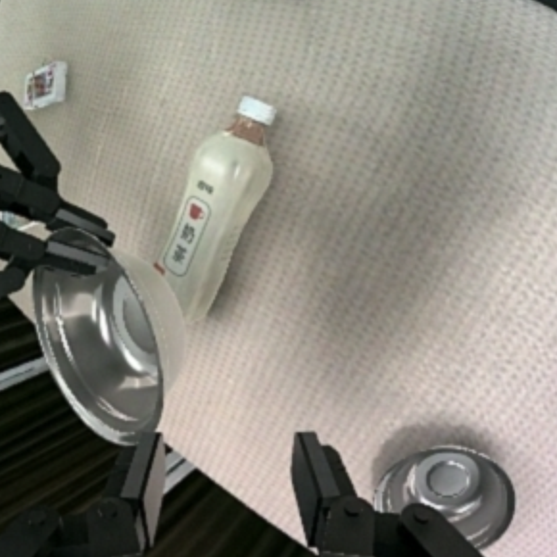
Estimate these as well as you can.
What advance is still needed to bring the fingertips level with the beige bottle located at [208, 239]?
226 millimetres

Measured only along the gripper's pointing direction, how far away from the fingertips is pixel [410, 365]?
180 millimetres

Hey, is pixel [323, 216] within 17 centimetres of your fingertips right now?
nope

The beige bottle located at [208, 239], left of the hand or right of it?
left

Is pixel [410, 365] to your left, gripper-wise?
nope

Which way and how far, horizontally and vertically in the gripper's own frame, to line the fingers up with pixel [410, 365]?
159 millimetres to the right and 46 millimetres down

